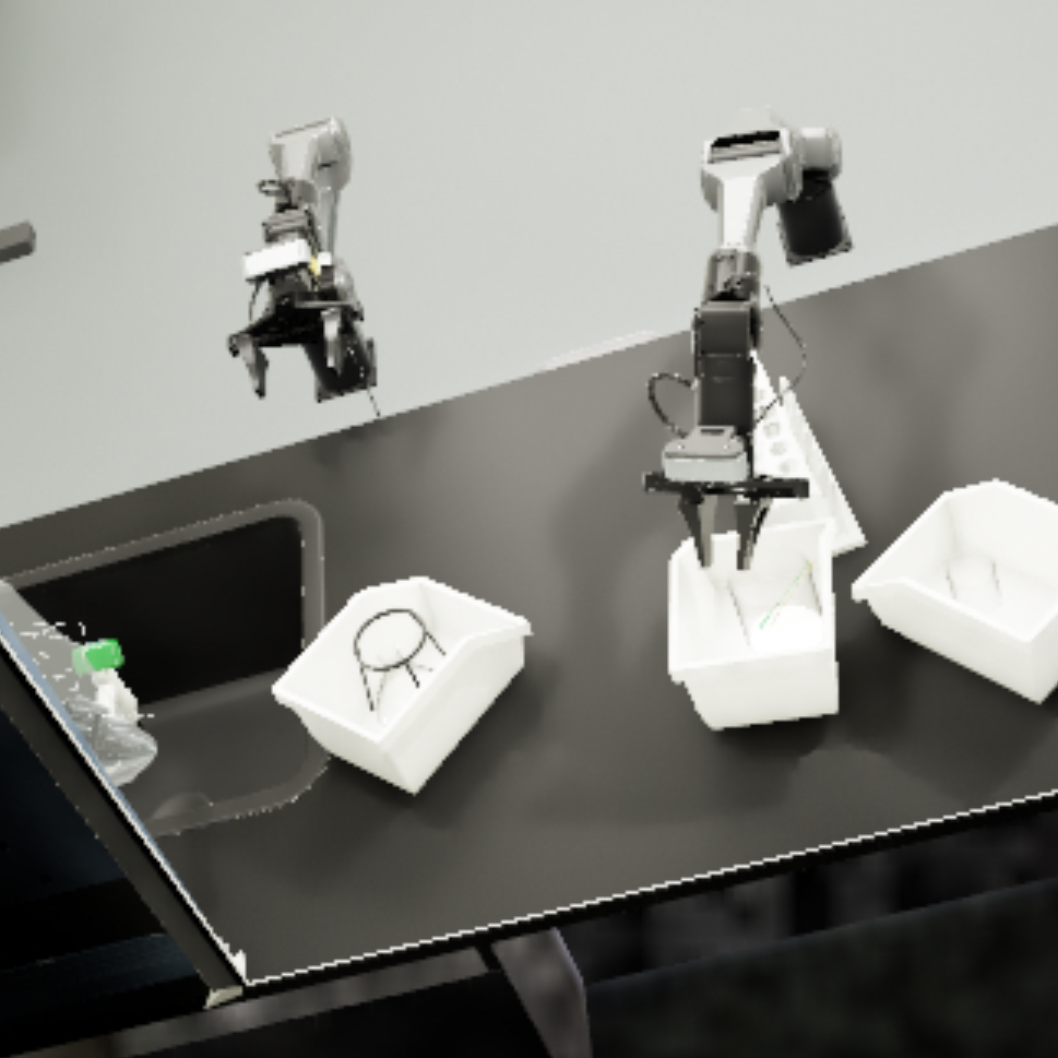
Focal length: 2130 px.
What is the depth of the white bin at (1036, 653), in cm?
204.8
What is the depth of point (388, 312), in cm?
392.0
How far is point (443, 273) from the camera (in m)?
3.944
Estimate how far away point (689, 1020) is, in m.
2.745
